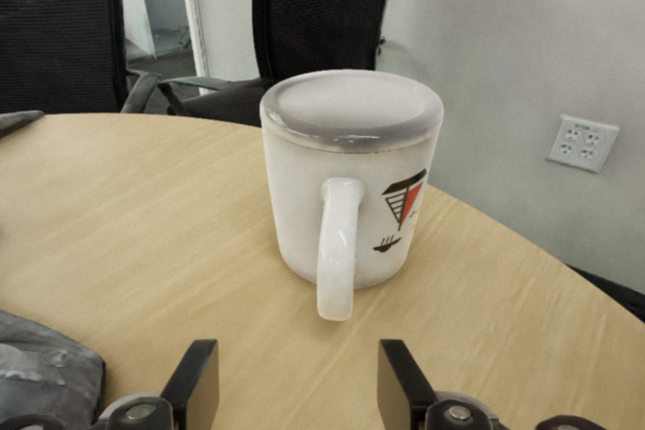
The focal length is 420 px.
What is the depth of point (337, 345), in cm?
22.1
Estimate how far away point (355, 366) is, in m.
0.21
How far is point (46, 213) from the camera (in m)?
0.32
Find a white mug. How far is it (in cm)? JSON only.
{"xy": [364, 139], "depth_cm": 18.7}
